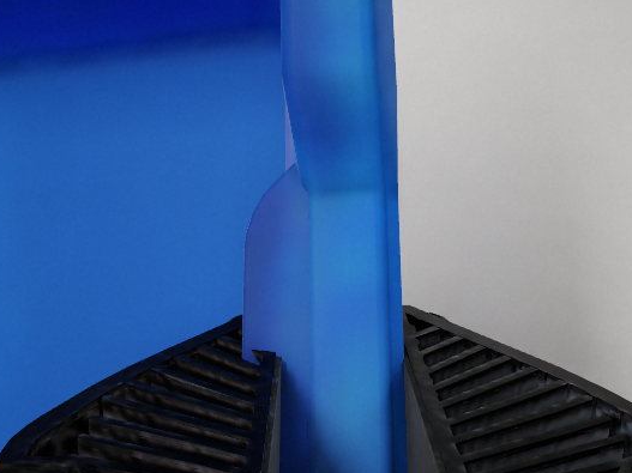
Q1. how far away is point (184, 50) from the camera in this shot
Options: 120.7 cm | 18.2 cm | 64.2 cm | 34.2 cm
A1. 18.2 cm

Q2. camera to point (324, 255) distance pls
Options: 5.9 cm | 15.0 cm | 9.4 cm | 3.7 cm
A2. 9.4 cm

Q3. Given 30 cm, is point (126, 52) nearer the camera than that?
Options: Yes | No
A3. Yes

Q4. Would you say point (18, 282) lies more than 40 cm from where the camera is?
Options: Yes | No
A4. No

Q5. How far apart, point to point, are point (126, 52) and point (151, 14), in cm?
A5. 1.5 cm

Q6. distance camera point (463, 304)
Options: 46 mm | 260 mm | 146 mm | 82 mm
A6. 260 mm

